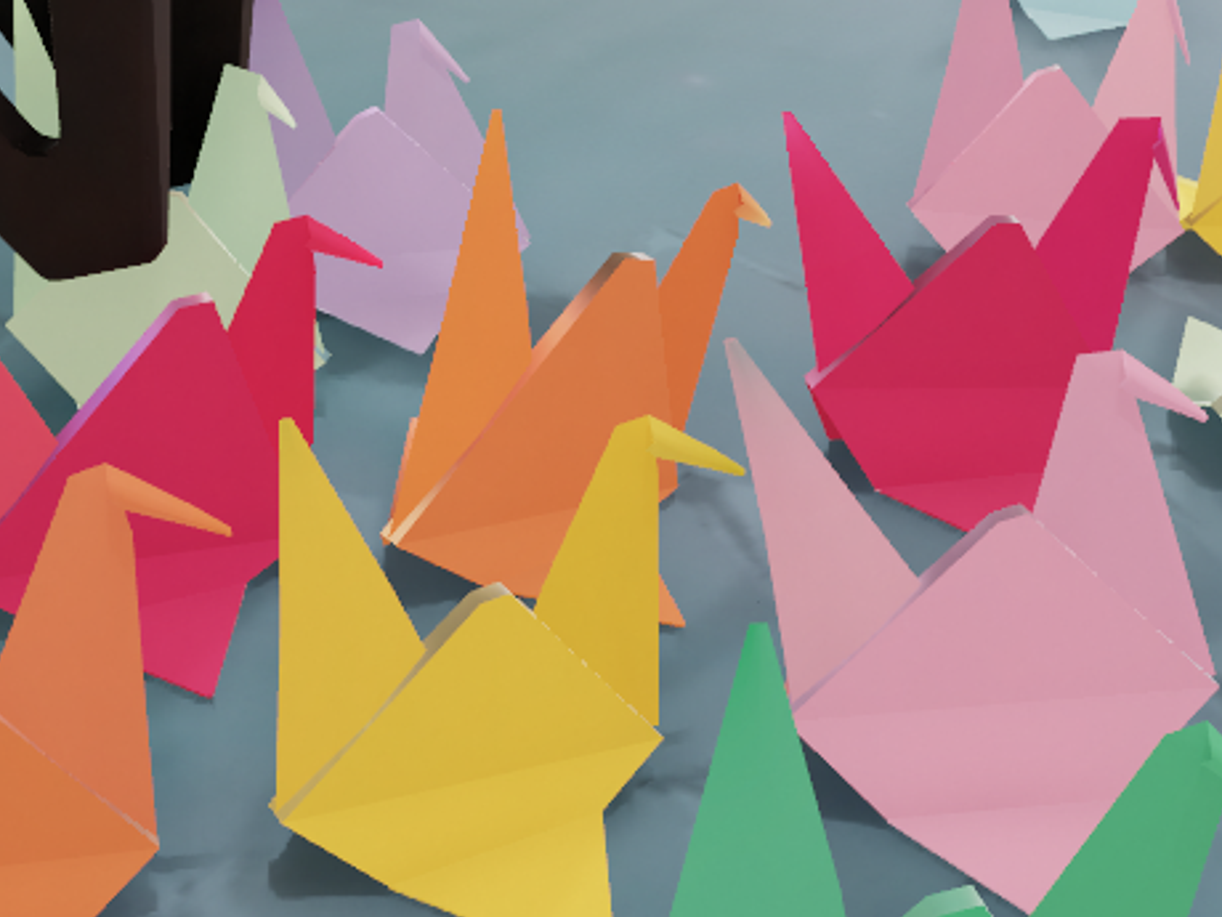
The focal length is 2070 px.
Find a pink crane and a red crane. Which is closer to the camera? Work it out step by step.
Pink crane: pixel (1010, 687), depth ≈ 17.8 cm
Red crane: pixel (1002, 317), depth ≈ 22.6 cm
Comparison: 17.8 < 22.6
Answer: pink crane
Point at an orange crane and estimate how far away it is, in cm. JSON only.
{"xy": [35, 796], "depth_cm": 15.9}
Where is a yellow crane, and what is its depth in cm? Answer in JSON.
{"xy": [466, 819], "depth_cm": 17.4}
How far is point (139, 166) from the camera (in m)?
0.21
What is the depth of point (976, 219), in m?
0.28
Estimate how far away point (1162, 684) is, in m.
0.18
